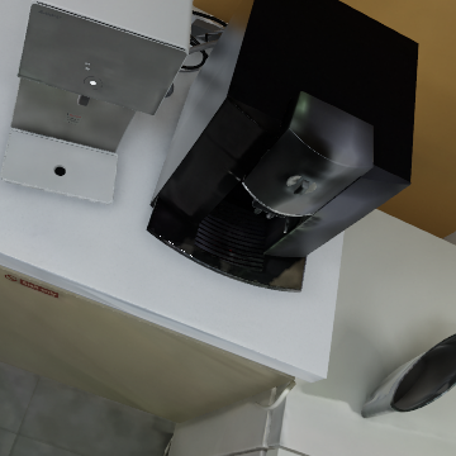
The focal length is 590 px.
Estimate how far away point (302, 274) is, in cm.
101.0
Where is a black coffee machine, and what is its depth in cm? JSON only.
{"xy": [260, 114], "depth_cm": 74.8}
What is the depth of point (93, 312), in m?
1.028
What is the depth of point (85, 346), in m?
1.204
